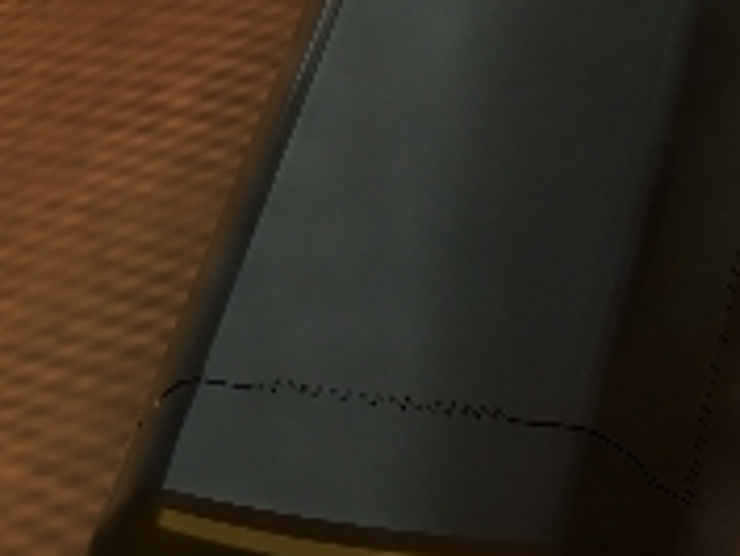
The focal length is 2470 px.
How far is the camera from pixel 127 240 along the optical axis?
0.804 feet

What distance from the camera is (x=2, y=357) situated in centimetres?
23.9

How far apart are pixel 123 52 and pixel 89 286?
0.037 metres

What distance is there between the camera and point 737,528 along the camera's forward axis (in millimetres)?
194

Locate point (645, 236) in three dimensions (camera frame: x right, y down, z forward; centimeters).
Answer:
(2.2, -0.3, 19.5)

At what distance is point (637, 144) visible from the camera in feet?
0.657

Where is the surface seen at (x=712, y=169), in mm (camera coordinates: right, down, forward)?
(28, -9, 203)

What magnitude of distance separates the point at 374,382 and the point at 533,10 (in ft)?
0.137

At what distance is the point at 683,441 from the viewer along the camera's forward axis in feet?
0.620

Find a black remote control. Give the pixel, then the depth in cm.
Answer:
(420, 520), 17.9 cm

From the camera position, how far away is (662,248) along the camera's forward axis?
19.5cm

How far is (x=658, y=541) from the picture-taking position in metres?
0.183

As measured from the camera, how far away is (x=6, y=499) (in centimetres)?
22.4
